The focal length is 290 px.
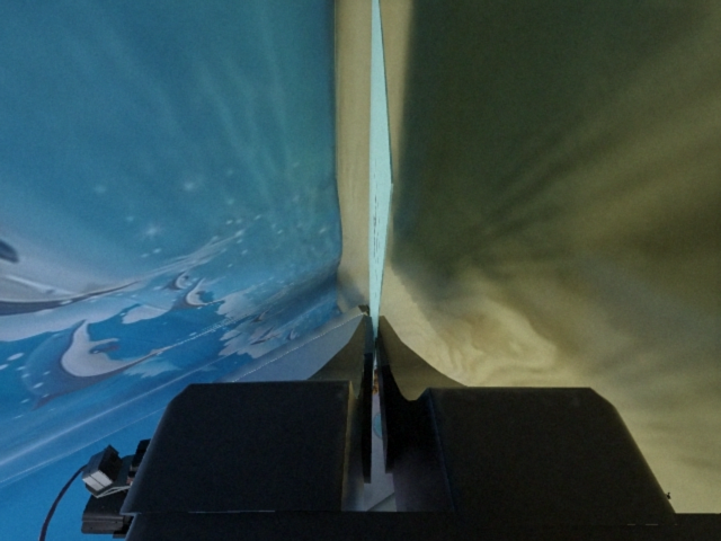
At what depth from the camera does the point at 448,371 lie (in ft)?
0.87

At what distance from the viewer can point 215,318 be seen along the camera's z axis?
0.43 metres

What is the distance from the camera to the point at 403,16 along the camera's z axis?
0.12 meters

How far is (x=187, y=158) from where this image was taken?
0.18m

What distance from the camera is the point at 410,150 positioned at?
16.1 centimetres

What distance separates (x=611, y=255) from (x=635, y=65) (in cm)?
4.9

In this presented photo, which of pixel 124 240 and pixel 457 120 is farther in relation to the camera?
pixel 124 240

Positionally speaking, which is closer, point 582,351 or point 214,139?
point 582,351

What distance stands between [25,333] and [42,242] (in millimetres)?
119

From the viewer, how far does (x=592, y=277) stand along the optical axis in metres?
0.10

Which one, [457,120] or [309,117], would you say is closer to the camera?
[457,120]

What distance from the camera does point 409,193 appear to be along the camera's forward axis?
0.18 metres

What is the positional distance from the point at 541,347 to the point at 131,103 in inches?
9.09

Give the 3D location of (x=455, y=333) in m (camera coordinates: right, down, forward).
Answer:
(0.071, 0.047, 0.215)

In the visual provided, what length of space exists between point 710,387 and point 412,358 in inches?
3.19

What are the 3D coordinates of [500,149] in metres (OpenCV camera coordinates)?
(0.052, -0.045, 0.107)

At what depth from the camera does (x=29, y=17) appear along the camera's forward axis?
4.01 inches
